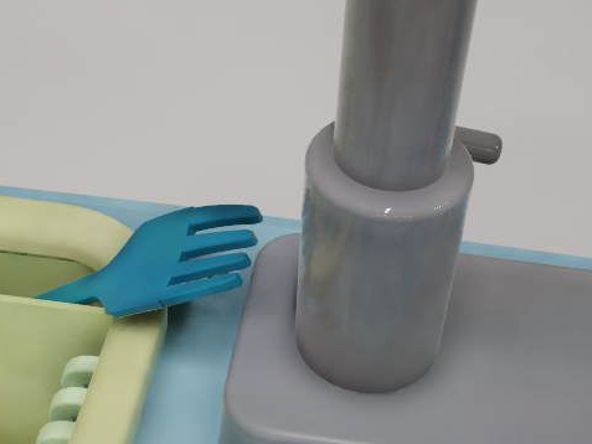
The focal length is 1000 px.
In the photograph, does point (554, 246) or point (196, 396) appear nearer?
point (196, 396)

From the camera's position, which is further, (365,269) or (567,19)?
(567,19)

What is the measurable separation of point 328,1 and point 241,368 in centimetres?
33.7

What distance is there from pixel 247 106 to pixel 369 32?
290 millimetres

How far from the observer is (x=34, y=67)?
0.430 metres

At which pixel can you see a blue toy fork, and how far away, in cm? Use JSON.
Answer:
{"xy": [165, 238], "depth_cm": 19.1}

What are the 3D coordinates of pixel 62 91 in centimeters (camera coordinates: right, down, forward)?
(-9.8, -5.5, 41.8)

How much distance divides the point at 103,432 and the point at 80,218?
54mm

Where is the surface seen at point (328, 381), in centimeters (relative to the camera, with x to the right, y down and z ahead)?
(0.5, 2.7, 17.0)

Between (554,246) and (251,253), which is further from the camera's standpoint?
(554,246)

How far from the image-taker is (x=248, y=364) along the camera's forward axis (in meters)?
0.173

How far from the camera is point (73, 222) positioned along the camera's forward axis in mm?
207

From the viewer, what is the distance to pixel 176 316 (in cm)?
20.0

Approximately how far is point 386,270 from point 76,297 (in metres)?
0.073

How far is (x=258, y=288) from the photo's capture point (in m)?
0.186

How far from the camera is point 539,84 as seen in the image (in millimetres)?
437

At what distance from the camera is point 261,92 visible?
0.424 m

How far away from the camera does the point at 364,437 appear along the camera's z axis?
0.163 m
